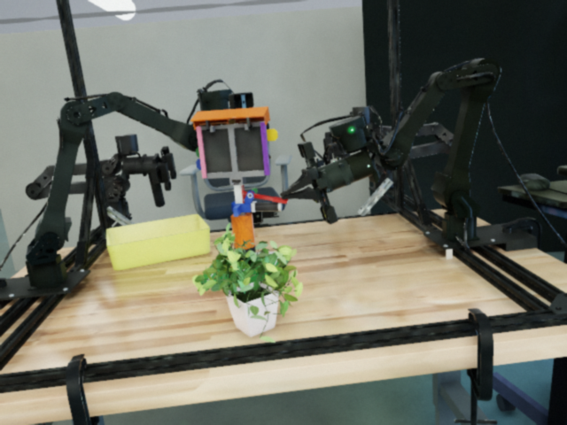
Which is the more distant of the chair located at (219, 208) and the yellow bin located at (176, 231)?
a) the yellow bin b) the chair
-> b) the chair
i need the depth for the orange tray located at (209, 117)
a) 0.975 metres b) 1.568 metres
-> a) 0.975 metres
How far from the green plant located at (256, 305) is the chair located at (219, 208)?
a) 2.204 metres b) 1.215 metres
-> a) 2.204 metres
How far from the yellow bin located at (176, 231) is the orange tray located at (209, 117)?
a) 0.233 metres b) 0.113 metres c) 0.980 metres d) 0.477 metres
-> d) 0.477 metres
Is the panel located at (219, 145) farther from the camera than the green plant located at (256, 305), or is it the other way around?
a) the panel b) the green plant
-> a) the panel
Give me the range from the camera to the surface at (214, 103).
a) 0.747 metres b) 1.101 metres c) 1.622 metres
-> b) 1.101 metres
